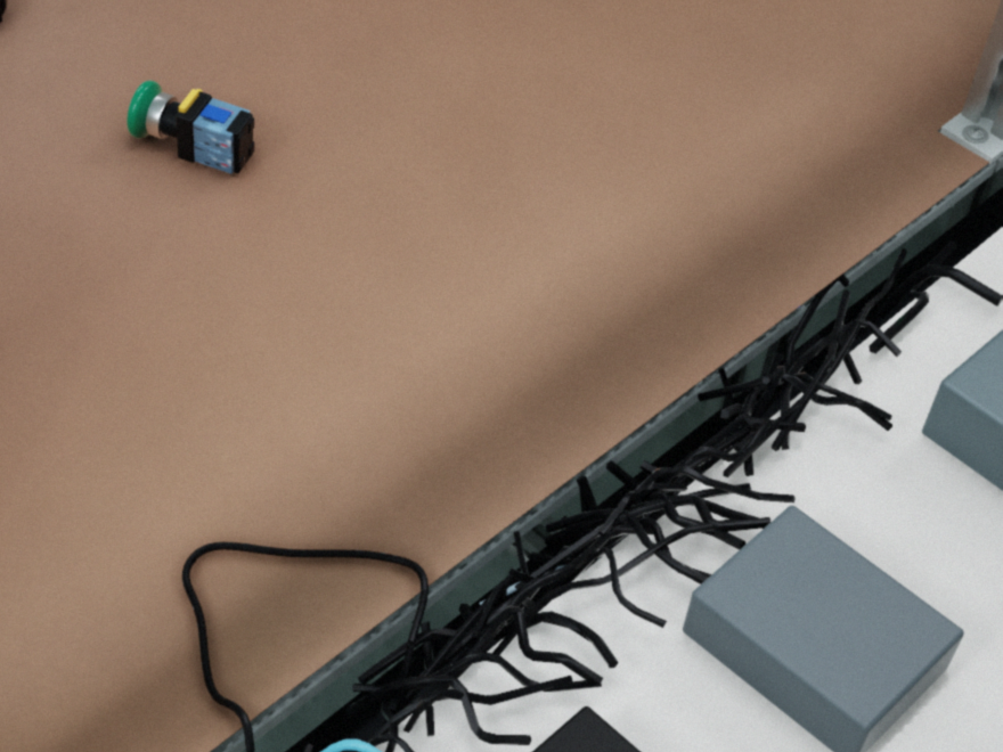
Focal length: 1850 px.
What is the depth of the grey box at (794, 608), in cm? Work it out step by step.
Physical size ≈ 12.5 cm
Edge pixels: (730, 557), (914, 703)
Size in pixels = sqrt((914 - 730)^2 + (703 - 557)^2) = 235 px
Distance from the camera = focal length * physical size / size in pixels = 1850 * 12.5 / 235 = 98.4 cm
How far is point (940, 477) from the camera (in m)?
1.121
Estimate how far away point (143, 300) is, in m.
1.169
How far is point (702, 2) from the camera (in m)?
1.387
